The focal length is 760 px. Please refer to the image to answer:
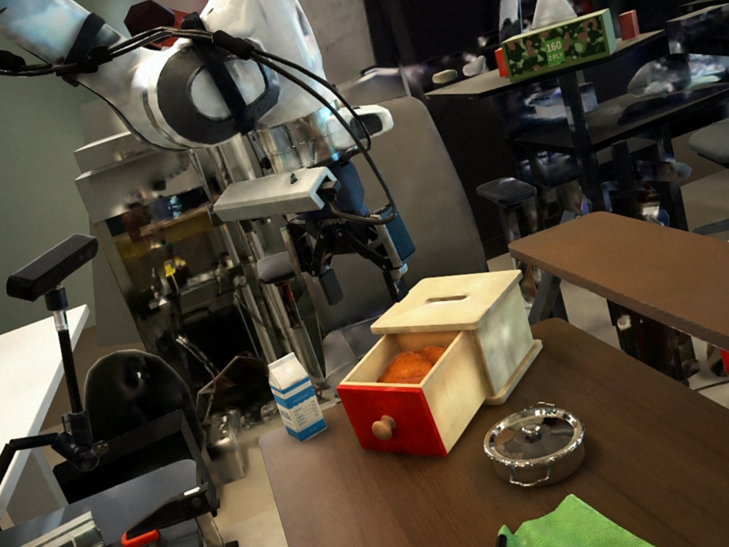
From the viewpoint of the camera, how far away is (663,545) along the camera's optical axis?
1.988ft

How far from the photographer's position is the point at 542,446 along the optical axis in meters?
0.73

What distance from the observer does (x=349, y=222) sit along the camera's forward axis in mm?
781

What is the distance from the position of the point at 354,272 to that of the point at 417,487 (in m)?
1.24

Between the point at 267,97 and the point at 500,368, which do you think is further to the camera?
the point at 500,368

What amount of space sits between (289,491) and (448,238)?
4.058 ft

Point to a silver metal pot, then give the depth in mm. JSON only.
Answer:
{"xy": [558, 468], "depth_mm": 715}

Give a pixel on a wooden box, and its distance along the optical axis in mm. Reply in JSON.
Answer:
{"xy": [475, 302], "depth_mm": 913}

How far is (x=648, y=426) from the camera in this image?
2.503ft

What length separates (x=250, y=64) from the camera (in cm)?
68.0

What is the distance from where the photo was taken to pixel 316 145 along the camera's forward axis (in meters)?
0.73

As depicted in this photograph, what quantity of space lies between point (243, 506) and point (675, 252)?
1.72 m

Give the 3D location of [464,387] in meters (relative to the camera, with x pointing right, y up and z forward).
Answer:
(0.113, -0.128, 0.860)

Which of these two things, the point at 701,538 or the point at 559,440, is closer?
the point at 701,538

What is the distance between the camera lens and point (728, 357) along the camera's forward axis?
1.86 m

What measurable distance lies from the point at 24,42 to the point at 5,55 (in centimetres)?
3.3

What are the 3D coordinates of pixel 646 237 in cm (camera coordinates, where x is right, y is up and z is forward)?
(33.3, 4.3, 90.0)

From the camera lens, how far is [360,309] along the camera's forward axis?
2035mm

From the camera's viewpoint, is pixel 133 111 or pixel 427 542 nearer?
pixel 427 542
